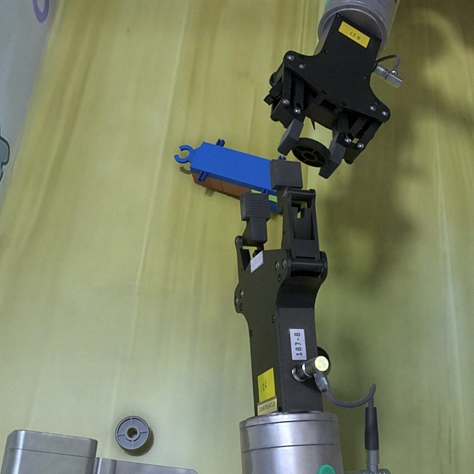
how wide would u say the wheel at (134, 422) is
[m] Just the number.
0.027
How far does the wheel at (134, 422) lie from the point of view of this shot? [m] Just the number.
0.613
